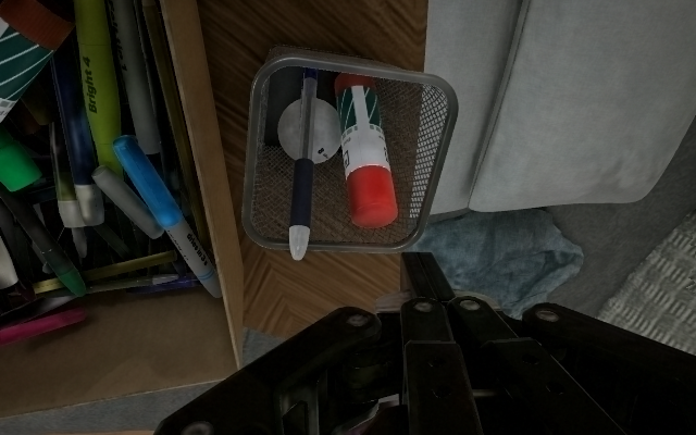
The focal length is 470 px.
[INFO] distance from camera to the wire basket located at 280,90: 31.3 centimetres
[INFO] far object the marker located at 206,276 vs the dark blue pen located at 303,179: The marker
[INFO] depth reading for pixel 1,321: 31.0 centimetres
